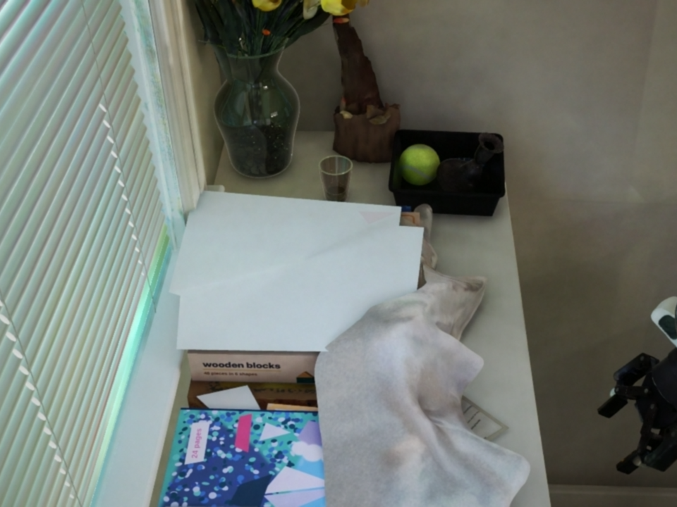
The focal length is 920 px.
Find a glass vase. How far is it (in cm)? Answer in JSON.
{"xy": [264, 110], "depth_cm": 138.6}
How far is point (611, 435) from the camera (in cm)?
206.1
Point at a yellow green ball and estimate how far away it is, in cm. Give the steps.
Location: (414, 170)
Endpoints: (412, 184), (424, 144)
Size in the image = sqrt((424 - 412)^2 + (184 - 144)^2) = 42 px
Physical size ≈ 6.4 cm
Depth = focal length * physical size / size in the image = 920 * 6.4 / 42 = 140.2 cm
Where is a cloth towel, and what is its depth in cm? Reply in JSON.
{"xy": [375, 439], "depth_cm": 96.7}
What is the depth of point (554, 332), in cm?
186.4
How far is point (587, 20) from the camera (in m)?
1.425
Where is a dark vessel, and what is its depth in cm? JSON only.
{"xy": [472, 180], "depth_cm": 139.4}
